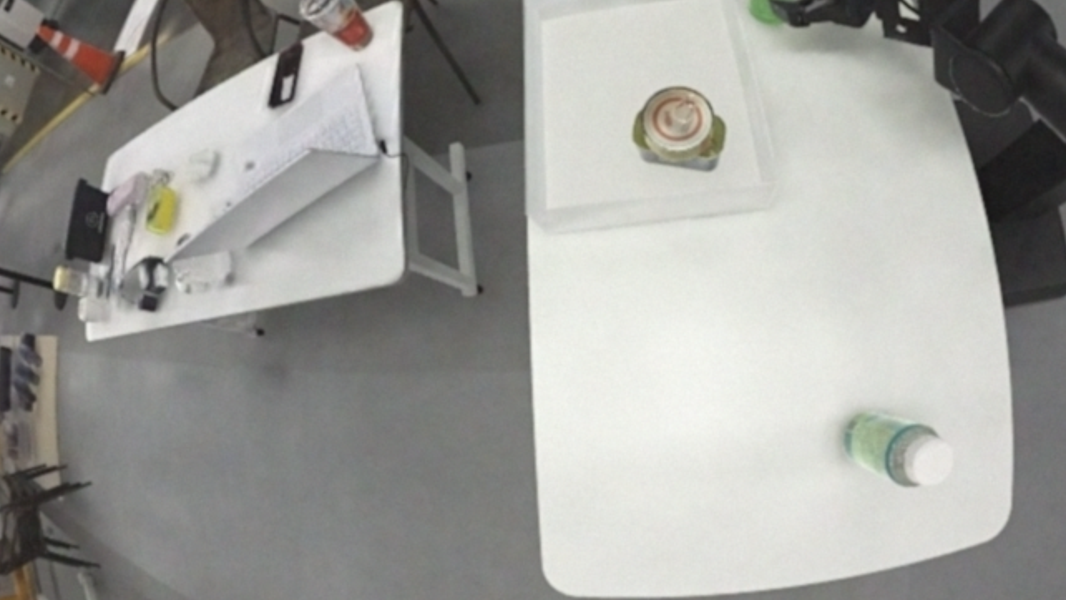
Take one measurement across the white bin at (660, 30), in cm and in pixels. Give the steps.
Real size ≈ 27.1 cm
Opposite edges: (524, 104), (755, 77)
Size in pixels = √((755 - 524)² + (104 - 77)²) = 233 px
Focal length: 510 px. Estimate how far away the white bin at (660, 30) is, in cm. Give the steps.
Distance from the camera = focal length · real size / size in pixels = 510 · 27.1 / 233 = 59.3 cm
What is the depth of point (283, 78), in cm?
92.2
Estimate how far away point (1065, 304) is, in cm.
104.0
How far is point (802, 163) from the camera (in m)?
0.558
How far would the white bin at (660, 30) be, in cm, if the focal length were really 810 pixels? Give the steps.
Distance from the camera = focal length · real size / size in pixels = 810 · 27.1 / 233 = 94.2 cm
